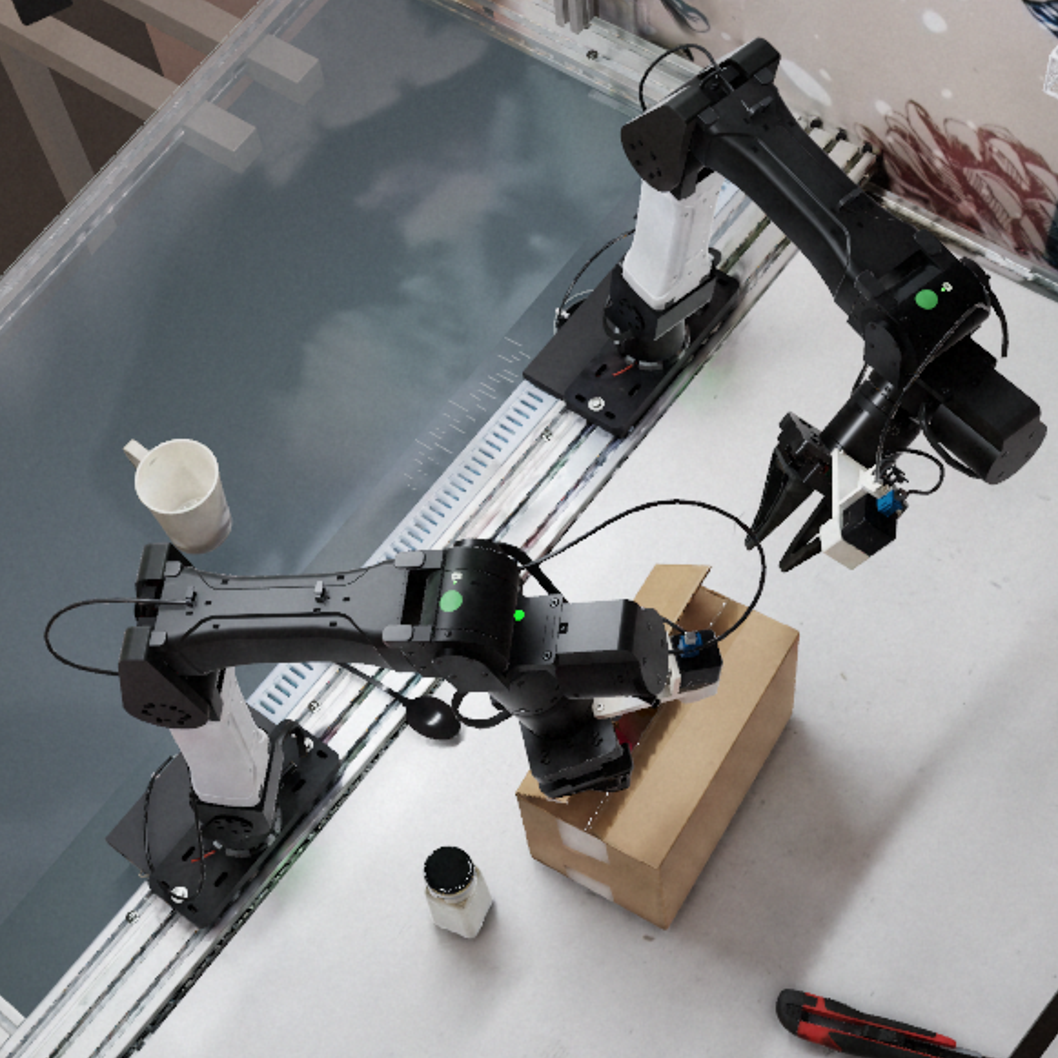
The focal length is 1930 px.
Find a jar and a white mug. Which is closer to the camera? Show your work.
Jar: pixel (467, 924), depth ~ 163.0 cm
White mug: pixel (181, 501), depth ~ 190.1 cm
Compare the depths: 163.0 < 190.1
Closer: jar
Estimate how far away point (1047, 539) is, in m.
1.711
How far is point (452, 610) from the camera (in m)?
1.213
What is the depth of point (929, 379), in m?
1.389
